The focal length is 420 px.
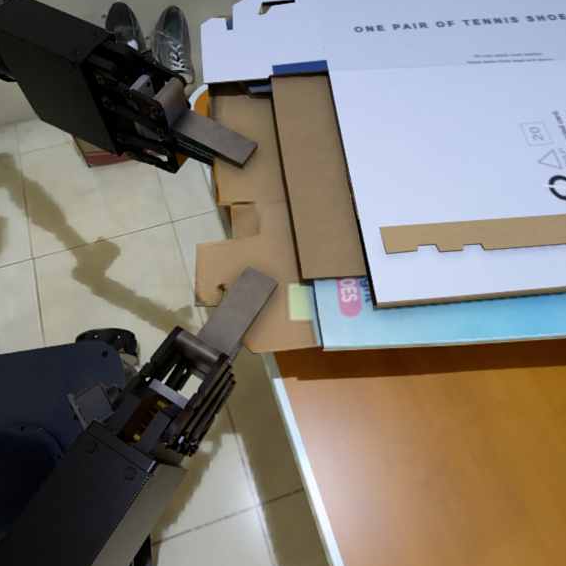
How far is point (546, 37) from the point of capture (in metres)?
0.38

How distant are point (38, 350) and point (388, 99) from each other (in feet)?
2.52

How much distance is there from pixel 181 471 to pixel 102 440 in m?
0.07

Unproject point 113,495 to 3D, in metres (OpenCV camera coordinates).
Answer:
(-0.077, 0.096, 0.183)

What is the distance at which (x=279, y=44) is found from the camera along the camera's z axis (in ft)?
1.19

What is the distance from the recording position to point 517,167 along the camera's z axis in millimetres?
315

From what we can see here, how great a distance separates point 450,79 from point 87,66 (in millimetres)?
277

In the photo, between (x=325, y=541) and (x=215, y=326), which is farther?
(x=325, y=541)

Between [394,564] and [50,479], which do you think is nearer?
[50,479]

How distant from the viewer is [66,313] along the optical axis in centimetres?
111.3

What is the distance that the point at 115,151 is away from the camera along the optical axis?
1.249 feet

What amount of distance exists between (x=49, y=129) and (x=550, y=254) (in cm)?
153.4

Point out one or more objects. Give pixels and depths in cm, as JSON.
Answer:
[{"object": "white shoe box", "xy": [500, 147], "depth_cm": 32.3}]

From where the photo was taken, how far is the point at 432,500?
322 mm

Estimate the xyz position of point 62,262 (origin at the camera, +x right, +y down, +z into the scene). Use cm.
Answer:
(-62.5, -5.5, 118.1)

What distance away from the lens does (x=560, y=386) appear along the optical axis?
369 millimetres

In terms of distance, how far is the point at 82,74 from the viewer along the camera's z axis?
0.31 meters

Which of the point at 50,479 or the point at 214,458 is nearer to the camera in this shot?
the point at 50,479
